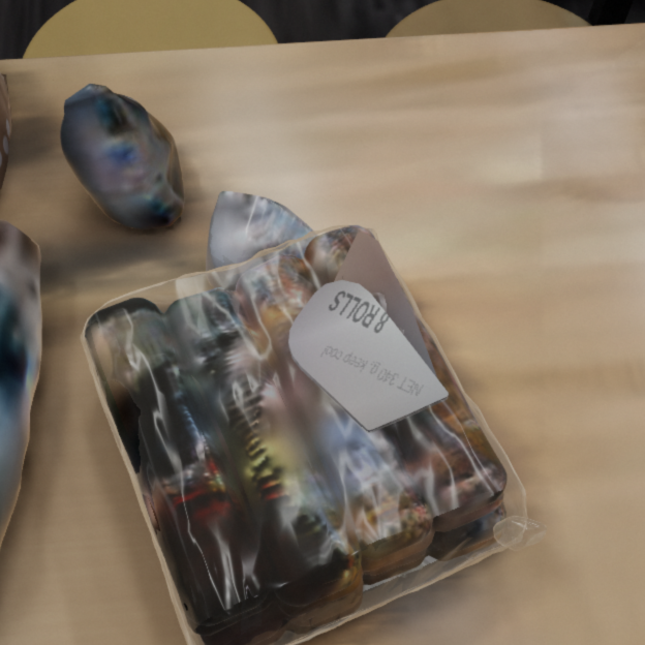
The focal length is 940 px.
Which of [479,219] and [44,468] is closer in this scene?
[44,468]

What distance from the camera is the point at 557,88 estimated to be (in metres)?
0.756

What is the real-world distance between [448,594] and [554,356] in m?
0.180

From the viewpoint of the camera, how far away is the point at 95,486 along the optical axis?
572 mm

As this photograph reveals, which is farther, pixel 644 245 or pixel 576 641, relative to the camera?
pixel 644 245

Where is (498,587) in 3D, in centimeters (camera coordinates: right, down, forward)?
(10.3, 15.5, 55.0)

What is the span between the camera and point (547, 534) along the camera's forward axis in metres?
0.567

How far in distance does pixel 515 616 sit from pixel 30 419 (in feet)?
1.051

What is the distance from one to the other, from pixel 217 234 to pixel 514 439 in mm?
229

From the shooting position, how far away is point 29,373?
570mm

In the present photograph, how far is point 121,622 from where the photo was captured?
1.743 ft

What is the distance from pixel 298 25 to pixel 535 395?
1705mm

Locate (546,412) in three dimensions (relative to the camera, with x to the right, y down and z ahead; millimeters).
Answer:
(144, 58, 609)

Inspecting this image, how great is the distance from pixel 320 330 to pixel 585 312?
22.1 cm

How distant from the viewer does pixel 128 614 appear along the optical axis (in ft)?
1.751

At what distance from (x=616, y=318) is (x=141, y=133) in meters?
0.343

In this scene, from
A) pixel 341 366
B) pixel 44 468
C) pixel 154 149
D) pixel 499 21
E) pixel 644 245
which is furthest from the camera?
pixel 499 21

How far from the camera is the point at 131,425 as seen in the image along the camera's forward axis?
0.504m

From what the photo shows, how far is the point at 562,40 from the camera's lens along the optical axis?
0.784 metres

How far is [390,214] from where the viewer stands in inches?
27.03

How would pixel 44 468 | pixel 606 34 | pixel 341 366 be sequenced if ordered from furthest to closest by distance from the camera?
pixel 606 34 > pixel 44 468 > pixel 341 366

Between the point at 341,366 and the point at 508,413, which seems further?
the point at 508,413

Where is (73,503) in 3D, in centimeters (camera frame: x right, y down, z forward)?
(-15.1, 11.0, 56.6)
